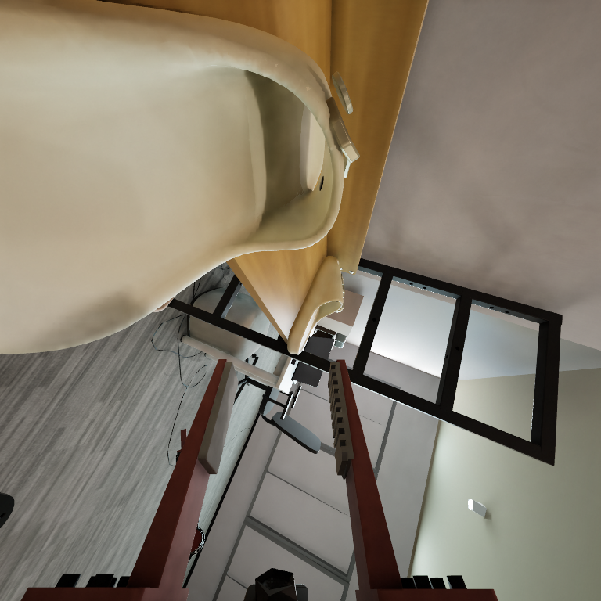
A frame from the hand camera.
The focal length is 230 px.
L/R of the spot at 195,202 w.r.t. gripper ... Left
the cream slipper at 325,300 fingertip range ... 39cm
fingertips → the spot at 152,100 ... 11cm
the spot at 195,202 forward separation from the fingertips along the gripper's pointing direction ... 4cm
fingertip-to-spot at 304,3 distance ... 26cm
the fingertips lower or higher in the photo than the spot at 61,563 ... Higher
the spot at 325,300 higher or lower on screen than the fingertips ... Higher
